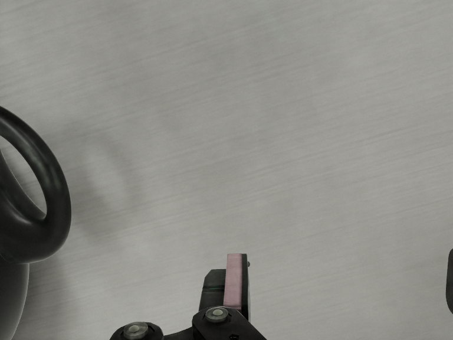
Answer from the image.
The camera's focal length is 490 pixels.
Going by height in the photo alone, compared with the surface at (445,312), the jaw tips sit higher.
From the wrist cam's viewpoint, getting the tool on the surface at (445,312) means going down.
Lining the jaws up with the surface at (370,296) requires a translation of 5.6 cm to the right and 9.5 cm down.
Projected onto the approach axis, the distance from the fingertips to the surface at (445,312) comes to 15.8 cm.
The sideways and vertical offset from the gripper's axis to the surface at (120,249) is 11.7 cm to the left and 6.2 cm down.
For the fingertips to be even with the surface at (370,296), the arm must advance 15.7 cm.
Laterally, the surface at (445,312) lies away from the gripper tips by 10.9 cm to the right.
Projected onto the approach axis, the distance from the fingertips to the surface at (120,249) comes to 15.5 cm.
